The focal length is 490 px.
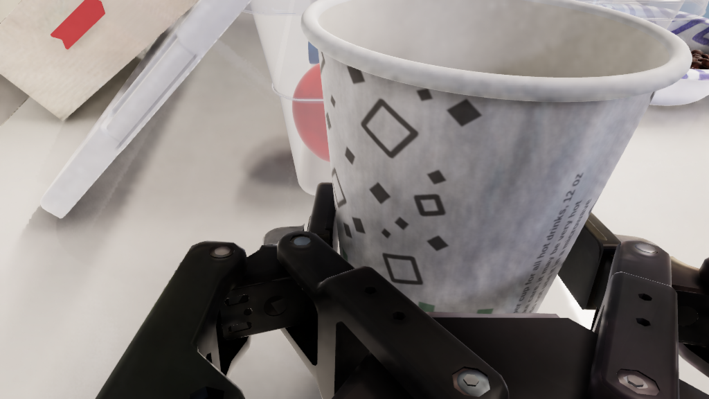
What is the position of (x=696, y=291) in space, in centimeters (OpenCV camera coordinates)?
(8.1, 2.2, 11.5)

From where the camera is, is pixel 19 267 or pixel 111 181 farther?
pixel 111 181

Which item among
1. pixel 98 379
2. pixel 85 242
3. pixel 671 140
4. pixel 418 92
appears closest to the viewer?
pixel 418 92

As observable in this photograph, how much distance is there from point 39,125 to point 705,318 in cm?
37.7

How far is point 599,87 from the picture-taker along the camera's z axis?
0.082m

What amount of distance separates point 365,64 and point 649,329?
7.0 cm

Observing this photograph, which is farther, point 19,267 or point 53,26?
point 53,26

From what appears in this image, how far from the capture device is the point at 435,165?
0.323 ft

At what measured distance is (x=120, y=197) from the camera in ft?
0.899

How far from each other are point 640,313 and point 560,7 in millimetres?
94

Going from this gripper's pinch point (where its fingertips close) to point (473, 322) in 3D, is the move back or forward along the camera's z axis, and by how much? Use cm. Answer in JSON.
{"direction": "back", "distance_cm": 7.5}

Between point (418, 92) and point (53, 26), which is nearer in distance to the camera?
point (418, 92)

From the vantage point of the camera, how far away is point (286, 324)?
121mm

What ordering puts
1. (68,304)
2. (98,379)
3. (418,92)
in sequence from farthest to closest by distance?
(68,304) → (98,379) → (418,92)

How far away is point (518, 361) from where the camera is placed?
8.7 cm

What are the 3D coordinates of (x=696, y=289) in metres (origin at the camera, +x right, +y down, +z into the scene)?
(0.082, 0.021, 0.116)

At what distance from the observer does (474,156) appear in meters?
0.094

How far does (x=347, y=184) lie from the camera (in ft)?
0.397

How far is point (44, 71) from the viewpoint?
31.1 centimetres

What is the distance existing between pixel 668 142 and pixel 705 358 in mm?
263

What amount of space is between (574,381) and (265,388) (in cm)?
13.4

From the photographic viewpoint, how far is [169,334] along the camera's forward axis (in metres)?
0.088

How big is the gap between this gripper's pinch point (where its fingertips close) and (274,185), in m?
0.136

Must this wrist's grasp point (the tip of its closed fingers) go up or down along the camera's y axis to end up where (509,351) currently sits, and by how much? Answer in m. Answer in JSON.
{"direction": "down", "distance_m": 0.027}

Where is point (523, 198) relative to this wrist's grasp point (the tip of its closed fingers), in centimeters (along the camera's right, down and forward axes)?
(0.6, -0.1, -7.2)

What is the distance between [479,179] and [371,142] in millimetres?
24

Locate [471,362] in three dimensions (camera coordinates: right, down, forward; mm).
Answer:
(19, 26, 77)
